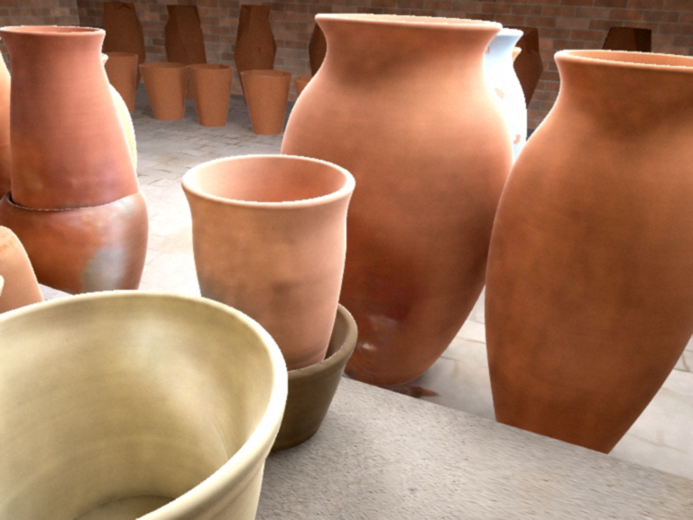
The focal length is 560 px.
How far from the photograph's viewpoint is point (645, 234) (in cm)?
87.0

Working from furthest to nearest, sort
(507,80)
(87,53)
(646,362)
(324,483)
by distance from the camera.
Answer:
(507,80), (87,53), (646,362), (324,483)

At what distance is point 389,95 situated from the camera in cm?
108.9

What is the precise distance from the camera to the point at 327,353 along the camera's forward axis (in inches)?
39.33

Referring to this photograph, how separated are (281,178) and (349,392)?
43.5cm

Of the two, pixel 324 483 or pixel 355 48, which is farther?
pixel 355 48

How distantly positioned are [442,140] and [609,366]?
507 millimetres

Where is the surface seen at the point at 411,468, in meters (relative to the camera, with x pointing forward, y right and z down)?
(0.921, 0.107, 0.340)

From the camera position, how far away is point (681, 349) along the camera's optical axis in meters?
1.005

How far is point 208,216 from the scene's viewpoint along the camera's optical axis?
75.5 cm

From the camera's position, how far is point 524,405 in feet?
3.633

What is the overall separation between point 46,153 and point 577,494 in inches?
56.38

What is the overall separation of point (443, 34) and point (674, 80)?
408mm

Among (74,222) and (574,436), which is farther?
(74,222)

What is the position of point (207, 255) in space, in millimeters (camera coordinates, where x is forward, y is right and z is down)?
(789, -194, -7)

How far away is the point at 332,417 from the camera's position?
1.023 metres

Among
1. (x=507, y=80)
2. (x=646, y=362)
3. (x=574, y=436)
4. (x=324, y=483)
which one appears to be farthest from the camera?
(x=507, y=80)

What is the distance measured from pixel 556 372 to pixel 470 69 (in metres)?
0.613

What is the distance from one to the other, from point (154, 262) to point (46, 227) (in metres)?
0.613

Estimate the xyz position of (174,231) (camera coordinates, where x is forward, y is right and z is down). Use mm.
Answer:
(2346, -716, -118)

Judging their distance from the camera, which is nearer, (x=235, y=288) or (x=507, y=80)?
(x=235, y=288)

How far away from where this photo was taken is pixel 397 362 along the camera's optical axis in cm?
136.1

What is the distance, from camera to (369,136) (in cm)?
108.5
